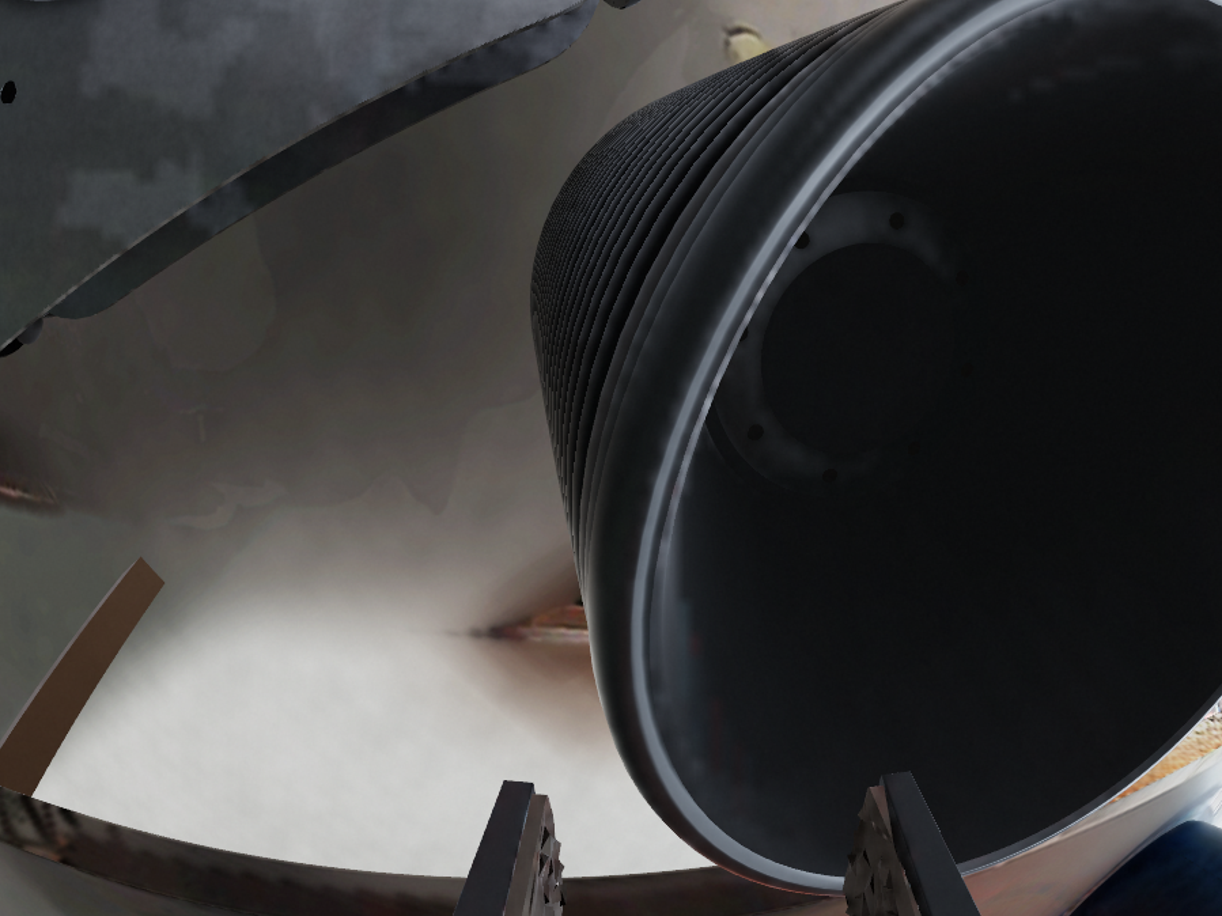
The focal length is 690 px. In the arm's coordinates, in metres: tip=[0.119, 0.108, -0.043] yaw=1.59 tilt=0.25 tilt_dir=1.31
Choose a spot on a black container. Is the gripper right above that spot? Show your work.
Black container: at (1002, 470)
Going straight down, the gripper lands at: (640, 660)
Error right in the image ≈ 0.220 m
Error up in the image ≈ -0.051 m (measured parallel to the ground, though from here the point appears above the landing spot)
Image right, in the arm's axes = (cos(yaw), sin(yaw)) = (cos(1.59), sin(1.59)) = (-0.019, 1.000)
Image up, in the arm's axes = (-sin(yaw), cos(yaw)) = (-1.000, -0.019)
Move = error right · image right + error up · image up = 0.220 · (-0.019, 1.000) + (-0.051) · (-1.000, -0.019) = (0.047, 0.221) m
Goal = tip + move = (0.119, 0.108) + (0.047, 0.221) = (0.166, 0.329) m
Distance to move = √(0.047² + 0.221²) = 0.226 m
Lined up (within 0.02 m)? 0.226 ≥ 0.02, so no
